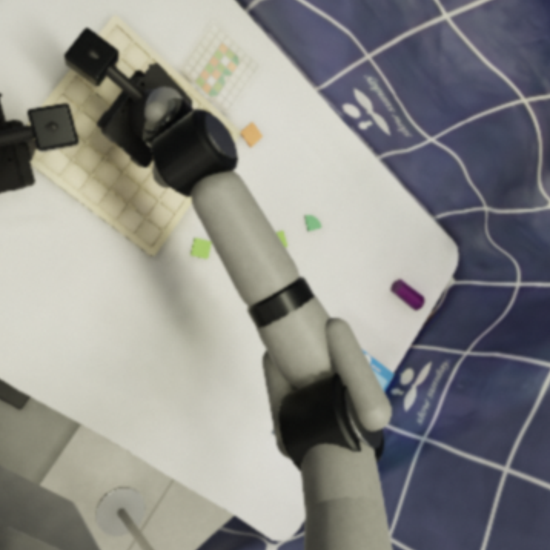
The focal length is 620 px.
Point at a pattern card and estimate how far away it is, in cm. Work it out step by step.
Location: (223, 79)
Endpoints: (195, 44), (244, 90)
Span in pixels = √((244 − 195)² + (90 − 44)²) = 67 px
True span ≈ 9.0 cm
Distance = focal length × true span / span in pixels = 620 × 9.0 / 67 = 83.3 cm
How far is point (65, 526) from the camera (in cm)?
61.8
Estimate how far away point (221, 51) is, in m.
0.867
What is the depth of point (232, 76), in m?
0.877
